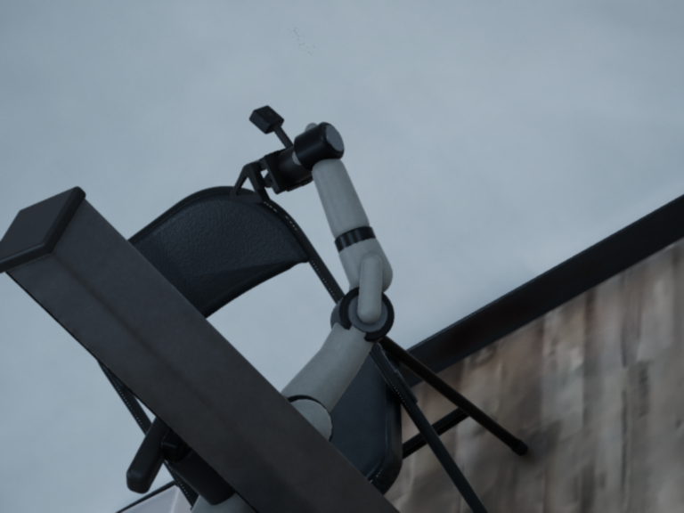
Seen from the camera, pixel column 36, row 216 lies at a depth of two hundred ninety-four centimetres.
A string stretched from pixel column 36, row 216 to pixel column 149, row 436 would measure thirty-nine centimetres.
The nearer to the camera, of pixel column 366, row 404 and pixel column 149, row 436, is pixel column 149, row 436.
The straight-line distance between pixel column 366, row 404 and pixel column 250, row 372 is seventy-seven centimetres.
